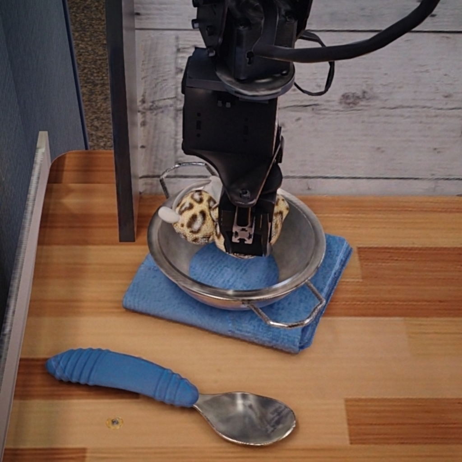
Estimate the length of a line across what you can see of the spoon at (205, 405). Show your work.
True size ≈ 13.1 cm
Edges: (50, 358), (291, 432)
Size in pixels = √((291 - 50)² + (432 - 358)²) = 252 px
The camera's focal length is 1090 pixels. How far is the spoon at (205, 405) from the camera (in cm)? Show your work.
Depth = focal length × true size / size in pixels = 1090 × 13.1 / 252 = 56.7 cm
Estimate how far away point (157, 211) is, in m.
0.61
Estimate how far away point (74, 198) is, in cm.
67.7
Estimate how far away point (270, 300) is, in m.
0.58
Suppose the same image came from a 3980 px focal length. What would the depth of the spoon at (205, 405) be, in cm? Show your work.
Depth = focal length × true size / size in pixels = 3980 × 13.1 / 252 = 206.9 cm
